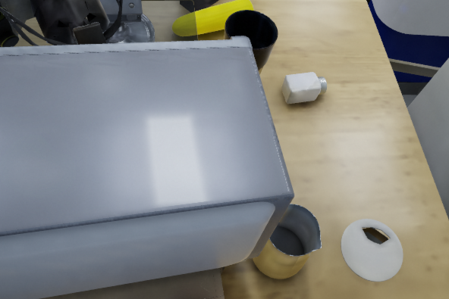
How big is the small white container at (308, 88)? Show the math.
True size ≈ 6.4 cm
Opposite edges: (282, 90), (320, 85)
Apparent size = √((320 - 282)² + (90 - 85)²) = 38 px
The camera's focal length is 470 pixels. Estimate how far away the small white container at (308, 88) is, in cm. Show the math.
Distance from the camera = focal length × true size / apparent size = 470 × 6.4 / 38 = 79.2 cm
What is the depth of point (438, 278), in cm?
66.2
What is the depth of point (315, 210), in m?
0.683
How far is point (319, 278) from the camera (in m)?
0.631
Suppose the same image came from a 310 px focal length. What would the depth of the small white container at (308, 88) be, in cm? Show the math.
Distance from the camera = focal length × true size / apparent size = 310 × 6.4 / 38 = 52.2 cm
